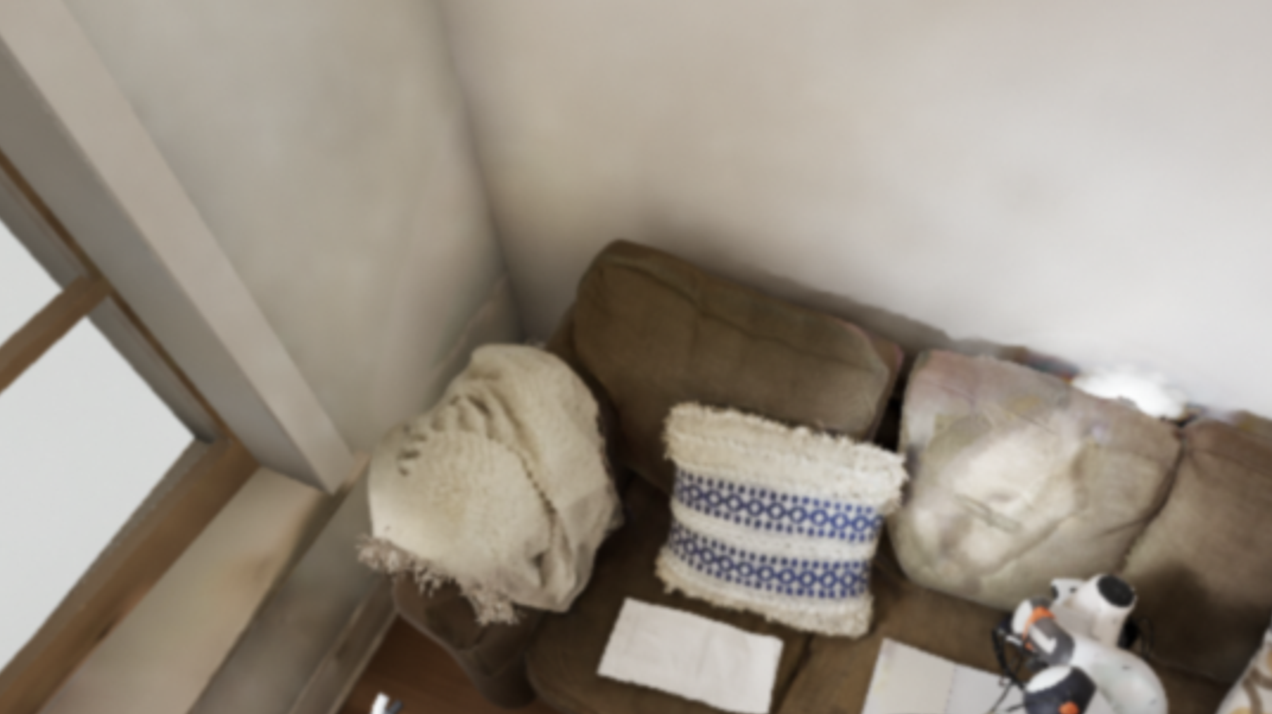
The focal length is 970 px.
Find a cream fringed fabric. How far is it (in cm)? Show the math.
Pixel: (530, 494)
Edge pixels: (389, 428), (609, 535)
Size in the image = sqrt((609 - 389)^2 + (535 - 428)^2) = 245 px
Real size: about 50.2 cm
Distance = focal length * real size / size in the image = 970 * 50.2 / 245 = 198.8 cm
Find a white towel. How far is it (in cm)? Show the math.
Pixel: (639, 653)
Edge pixels: (612, 634), (773, 679)
Size in the image = sqrt((773 - 612)^2 + (679 - 634)^2) = 167 px
Real size: about 34.3 cm
Distance = focal length * real size / size in the image = 970 * 34.3 / 167 = 199.2 cm
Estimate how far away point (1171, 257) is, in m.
1.713
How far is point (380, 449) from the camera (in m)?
1.958
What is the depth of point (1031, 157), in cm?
165.2
